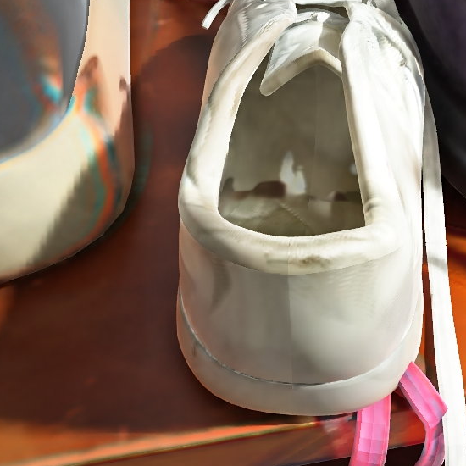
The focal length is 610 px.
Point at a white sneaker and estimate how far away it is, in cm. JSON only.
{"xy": [328, 219], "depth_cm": 17.8}
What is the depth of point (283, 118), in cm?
20.7
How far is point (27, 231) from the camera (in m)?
0.17
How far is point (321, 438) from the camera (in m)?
0.17
